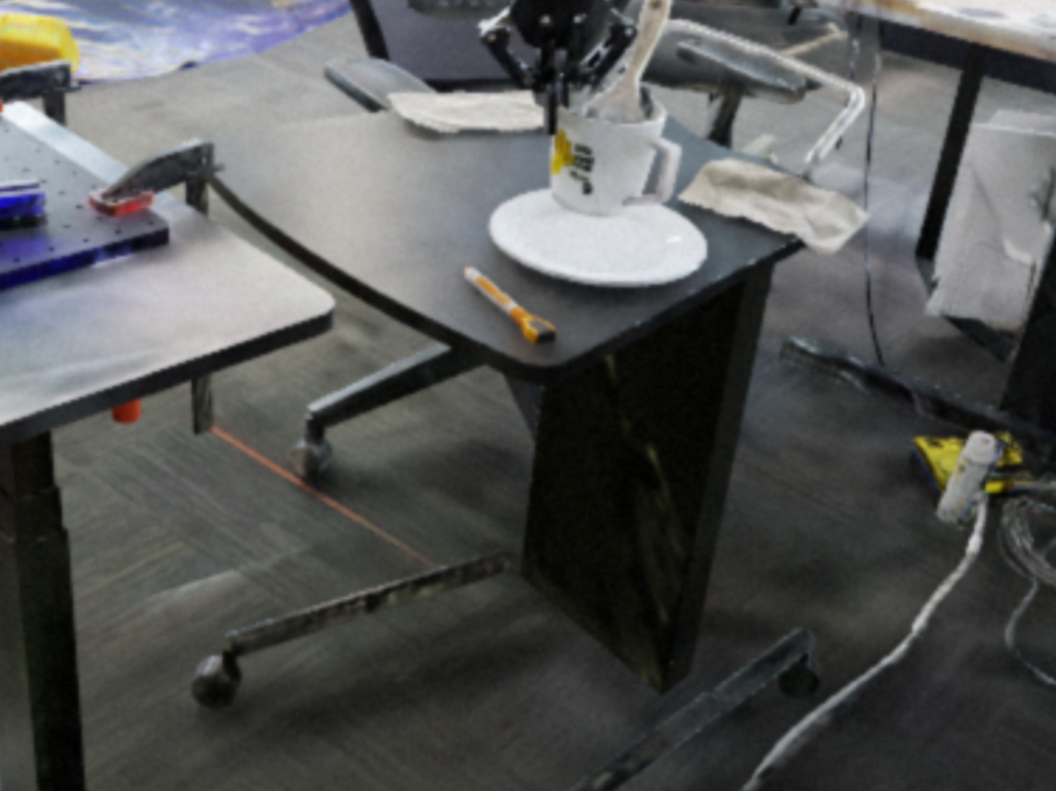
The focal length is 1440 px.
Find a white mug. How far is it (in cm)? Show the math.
Pixel: (584, 170)
Edge pixels: (551, 152), (680, 152)
Apparent size = 680 - 551 = 129 px
True size ~ 11.0 cm
Distance = focal length * true size / apparent size = 1440 * 11.0 / 129 = 122.8 cm
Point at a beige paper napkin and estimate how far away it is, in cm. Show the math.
Pixel: (756, 198)
Edge pixels: (698, 172), (854, 233)
Apparent size = sqrt((854 - 698)**2 + (233 - 172)**2) = 168 px
True size ~ 15.9 cm
Distance = focal length * true size / apparent size = 1440 * 15.9 / 168 = 136.3 cm
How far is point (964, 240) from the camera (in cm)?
245.0
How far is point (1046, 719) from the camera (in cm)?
182.7
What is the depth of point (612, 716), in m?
1.748
